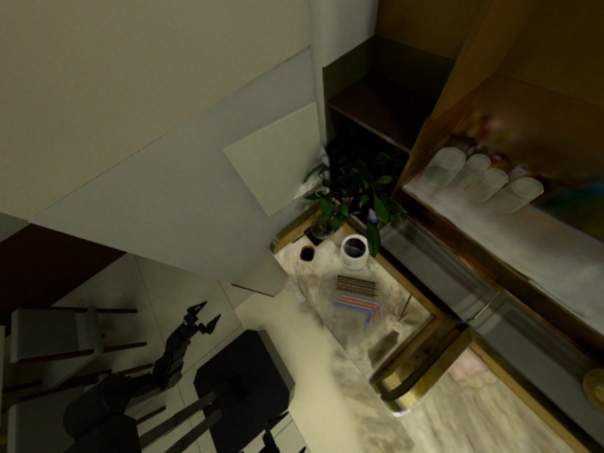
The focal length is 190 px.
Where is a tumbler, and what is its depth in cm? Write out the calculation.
Pixel: (442, 161)
Edge pixels: (432, 157), (455, 175)
Size in pixels = √((455 - 432)² + (175 - 157)²) = 29 px
Physical size ≈ 7.5 cm
Distance from the camera = focal length × physical size / size in pixels = 190 × 7.5 / 29 = 49.1 cm
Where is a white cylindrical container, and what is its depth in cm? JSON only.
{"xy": [358, 243], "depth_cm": 99.0}
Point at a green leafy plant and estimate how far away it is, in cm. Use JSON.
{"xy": [357, 183], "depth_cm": 68.2}
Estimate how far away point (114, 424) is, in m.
0.582
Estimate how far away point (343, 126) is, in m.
0.712
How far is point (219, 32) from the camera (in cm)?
36.7
